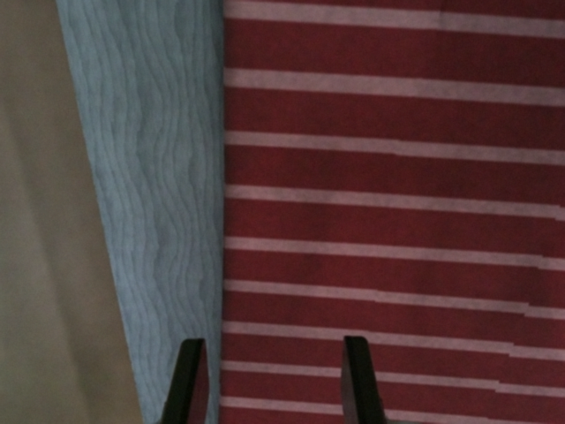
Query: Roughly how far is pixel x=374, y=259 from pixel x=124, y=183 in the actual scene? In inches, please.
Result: I get 4.8 inches.
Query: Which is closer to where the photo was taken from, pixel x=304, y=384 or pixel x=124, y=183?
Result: That's pixel x=124, y=183.
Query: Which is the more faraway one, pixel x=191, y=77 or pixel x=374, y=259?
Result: That would be pixel x=374, y=259.
